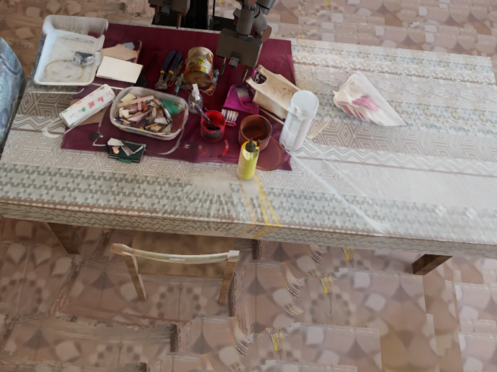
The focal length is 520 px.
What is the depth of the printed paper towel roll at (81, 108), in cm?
199.9
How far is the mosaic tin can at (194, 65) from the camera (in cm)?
216.3
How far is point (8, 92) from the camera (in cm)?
201.2
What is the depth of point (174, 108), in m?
2.067
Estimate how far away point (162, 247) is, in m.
2.191
